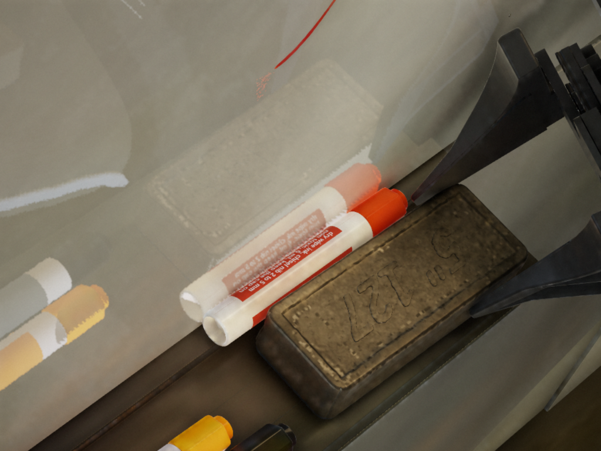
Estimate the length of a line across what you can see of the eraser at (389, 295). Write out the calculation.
Real span: about 5.6 cm
Opposite edges: (355, 249), (427, 348)
Span in the image = sqrt((427 - 355)^2 + (348 - 249)^2) = 122 px
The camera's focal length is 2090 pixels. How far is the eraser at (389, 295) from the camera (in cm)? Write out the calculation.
Depth = focal length * real span / span in the image = 2090 * 5.6 / 122 = 95.9 cm
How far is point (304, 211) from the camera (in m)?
0.901
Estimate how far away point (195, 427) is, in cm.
88.0
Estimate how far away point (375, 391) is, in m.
0.931
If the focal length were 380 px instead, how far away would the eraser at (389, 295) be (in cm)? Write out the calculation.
Depth = focal length * real span / span in the image = 380 * 5.6 / 122 = 17.4 cm
